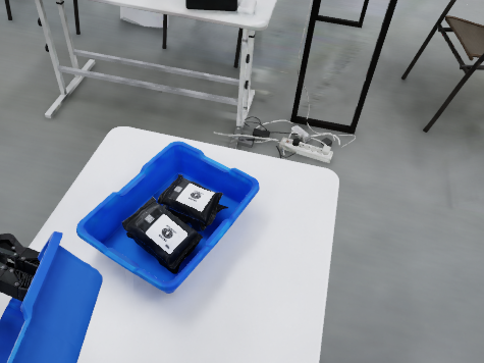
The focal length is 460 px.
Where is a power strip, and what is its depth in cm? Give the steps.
Position in the image: (301, 147)
Endpoints: (281, 140), (332, 155)
Span in pixels = sqrt((332 - 281)^2 + (155 - 140)^2) = 53 px
Real span: about 26.0 cm
Depth = focal length * real span / span in pixels = 460 * 26.0 / 53 = 225.7 cm
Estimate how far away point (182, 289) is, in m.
0.877
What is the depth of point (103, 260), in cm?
90.6
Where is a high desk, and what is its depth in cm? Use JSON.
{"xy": [367, 82], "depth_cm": 215.3}
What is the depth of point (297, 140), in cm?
224.3
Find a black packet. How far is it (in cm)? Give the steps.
Position in the image: (154, 223)
Endpoints: (137, 210), (186, 252)
Span in pixels = sqrt((186 - 137)^2 + (252 - 210)^2) = 65 px
Real span: about 12.6 cm
Depth = focal length * real span / span in pixels = 460 * 12.6 / 65 = 89.2 cm
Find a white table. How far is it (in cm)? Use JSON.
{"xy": [264, 2], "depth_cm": 180.3}
